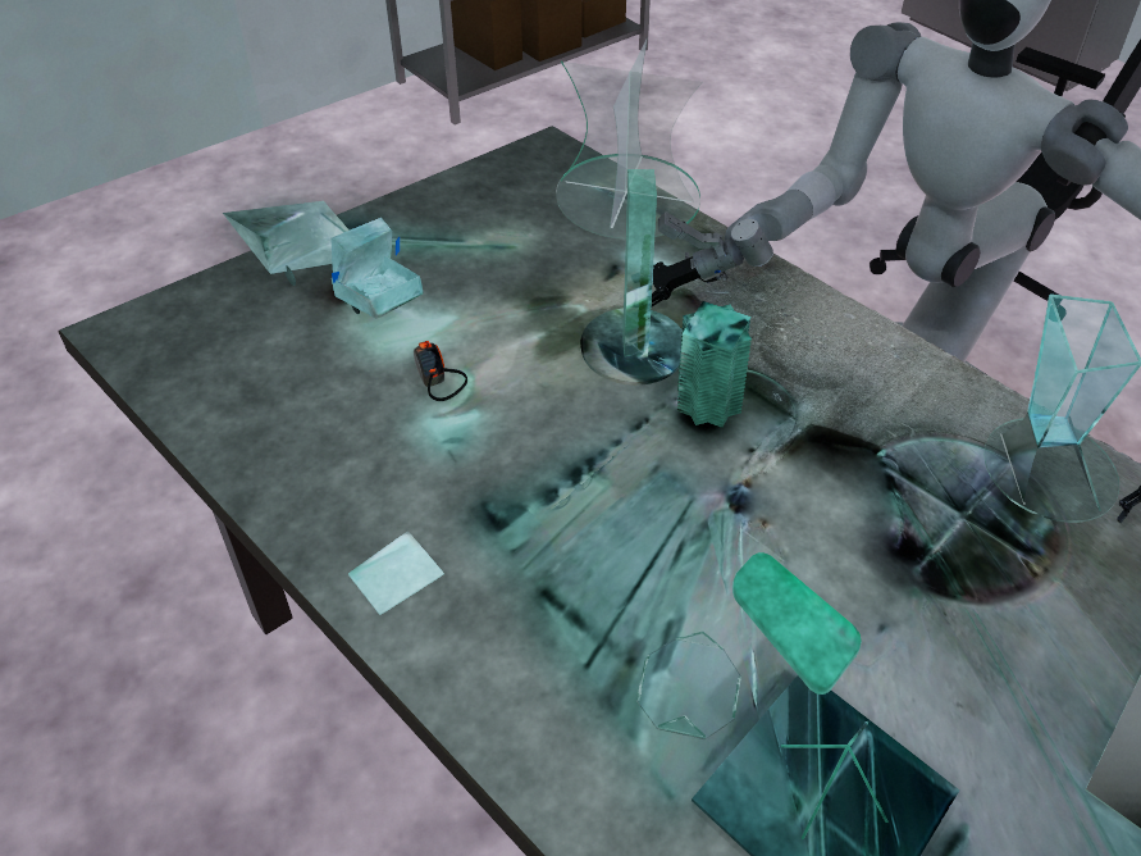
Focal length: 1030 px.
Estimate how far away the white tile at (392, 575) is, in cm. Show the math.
Real span ~ 11.2 cm
Edges: (364, 595), (426, 552)
Apparent span = sqrt((426 - 364)**2 + (595 - 552)**2) = 75 px
Distance = focal length * real span / apparent span = 1030 * 11.2 / 75 = 153.8 cm
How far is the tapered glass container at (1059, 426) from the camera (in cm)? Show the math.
Real span ~ 38.4 cm
Edges: (1043, 517), (1082, 298)
Apparent span = sqrt((1082 - 1043)**2 + (517 - 298)**2) = 222 px
Distance = focal length * real span / apparent span = 1030 * 38.4 / 222 = 178.2 cm
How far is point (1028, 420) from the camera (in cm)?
178.2
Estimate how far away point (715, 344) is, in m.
1.744
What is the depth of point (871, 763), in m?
1.409
